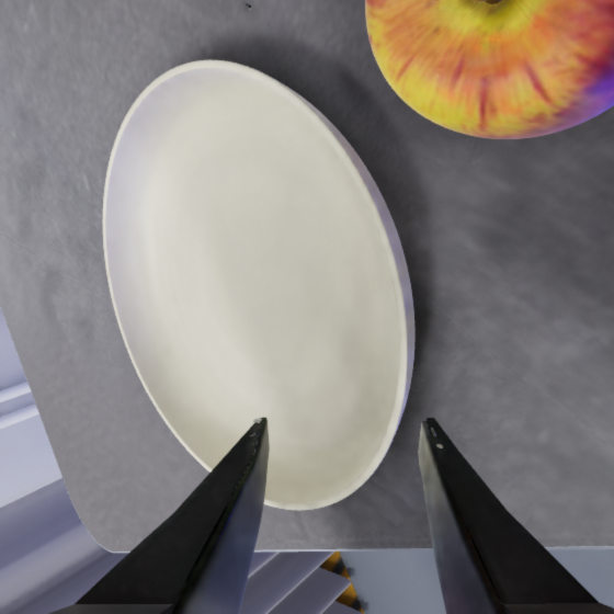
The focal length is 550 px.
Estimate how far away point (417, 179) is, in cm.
19.9
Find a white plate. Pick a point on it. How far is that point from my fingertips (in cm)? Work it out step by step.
Where the fingertips would meet: pixel (342, 436), depth: about 14.2 cm
White plate: pixel (232, 310), depth: about 27.9 cm
Ahead = object depth - fingertip depth = 27.9 - 14.2 = 13.7 cm
Right of the fingertips: about -5.8 cm
Down from the fingertips: about -2.0 cm
Total distance = sqrt(ahead^2 + right^2 + down^2) = sqrt(13.7^2 + (-5.8)^2 + (-2.0)^2) = 15.0 cm
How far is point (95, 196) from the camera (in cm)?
35.3
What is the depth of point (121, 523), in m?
0.44
